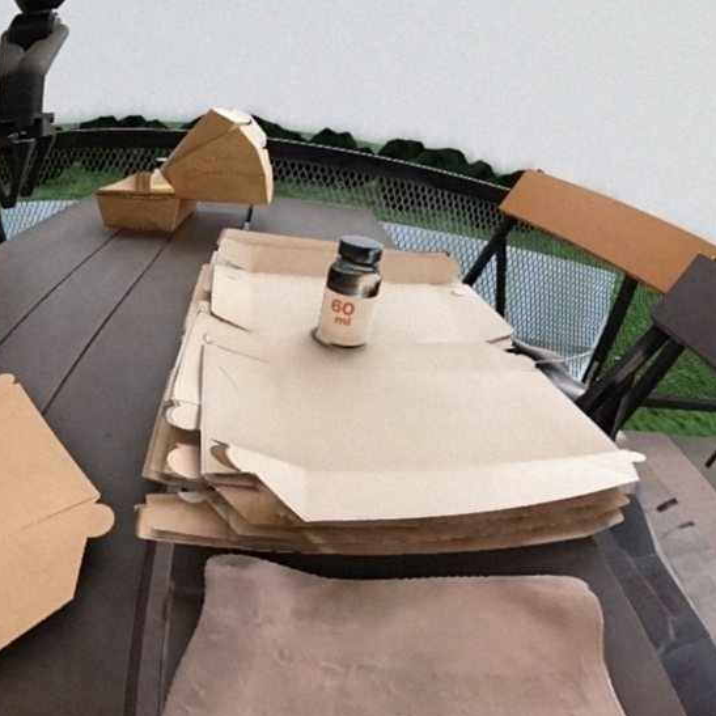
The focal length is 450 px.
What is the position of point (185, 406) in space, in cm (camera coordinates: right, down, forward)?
(-8.8, 2.4, 21.7)

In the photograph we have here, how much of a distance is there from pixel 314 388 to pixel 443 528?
0.119 meters

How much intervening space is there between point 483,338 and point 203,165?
0.411 meters

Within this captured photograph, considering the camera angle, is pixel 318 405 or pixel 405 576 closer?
pixel 405 576

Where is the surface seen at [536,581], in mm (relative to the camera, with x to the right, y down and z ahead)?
(79, 99, 172)

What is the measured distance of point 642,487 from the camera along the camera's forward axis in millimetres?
1337

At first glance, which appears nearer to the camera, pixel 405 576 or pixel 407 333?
pixel 405 576

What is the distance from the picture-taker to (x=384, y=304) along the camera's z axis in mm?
426

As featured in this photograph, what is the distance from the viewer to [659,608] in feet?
1.490

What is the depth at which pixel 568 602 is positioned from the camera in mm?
161

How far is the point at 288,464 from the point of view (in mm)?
200

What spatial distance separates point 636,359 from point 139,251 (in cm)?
64.5

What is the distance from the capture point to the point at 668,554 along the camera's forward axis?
106.2 cm

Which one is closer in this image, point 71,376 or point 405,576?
point 405,576

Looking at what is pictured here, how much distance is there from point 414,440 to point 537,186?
2.631ft

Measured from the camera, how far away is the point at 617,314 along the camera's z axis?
1.343 metres

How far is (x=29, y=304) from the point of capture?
34.7 cm

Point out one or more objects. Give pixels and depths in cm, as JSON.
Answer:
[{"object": "flat cardboard box blanks", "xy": [275, 412], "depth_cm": 24.0}, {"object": "folded lunch box", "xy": [203, 136], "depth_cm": 50.8}, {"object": "dark bottle", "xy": [340, 331], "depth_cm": 32.8}]
